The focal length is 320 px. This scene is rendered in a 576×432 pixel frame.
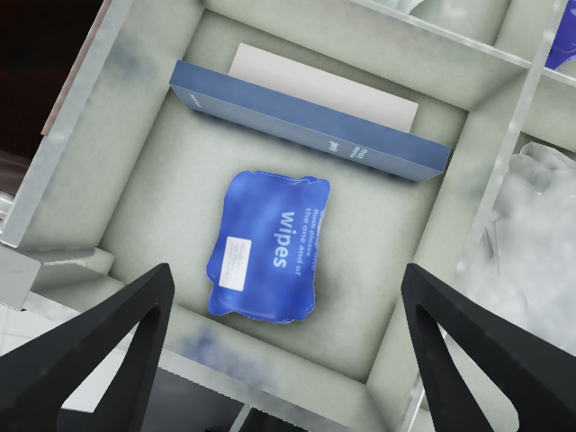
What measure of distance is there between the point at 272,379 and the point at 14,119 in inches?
20.88

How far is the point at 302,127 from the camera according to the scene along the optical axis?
8.09 inches

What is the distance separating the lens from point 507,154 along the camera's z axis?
177 millimetres

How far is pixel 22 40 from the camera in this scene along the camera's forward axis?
0.430 m

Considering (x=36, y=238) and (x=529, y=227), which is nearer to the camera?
(x=36, y=238)

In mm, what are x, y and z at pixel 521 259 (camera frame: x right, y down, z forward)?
(141, 26, 196)

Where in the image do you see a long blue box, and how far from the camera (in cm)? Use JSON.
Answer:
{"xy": [354, 144], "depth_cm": 20.5}

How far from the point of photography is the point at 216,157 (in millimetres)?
240

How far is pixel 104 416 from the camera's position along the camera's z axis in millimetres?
95

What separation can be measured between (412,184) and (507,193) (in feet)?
0.192

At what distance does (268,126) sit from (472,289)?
168 mm

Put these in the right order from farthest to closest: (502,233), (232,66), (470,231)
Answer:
(232,66), (502,233), (470,231)

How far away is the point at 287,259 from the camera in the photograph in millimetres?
214

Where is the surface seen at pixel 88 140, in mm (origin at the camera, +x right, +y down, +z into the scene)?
(-114, -43, 185)

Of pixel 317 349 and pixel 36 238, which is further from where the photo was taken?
pixel 317 349

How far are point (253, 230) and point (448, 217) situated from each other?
0.415 ft

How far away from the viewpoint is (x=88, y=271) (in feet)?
0.686

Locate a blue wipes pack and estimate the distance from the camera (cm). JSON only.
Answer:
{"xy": [247, 283], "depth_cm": 21.7}

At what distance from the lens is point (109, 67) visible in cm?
17.8
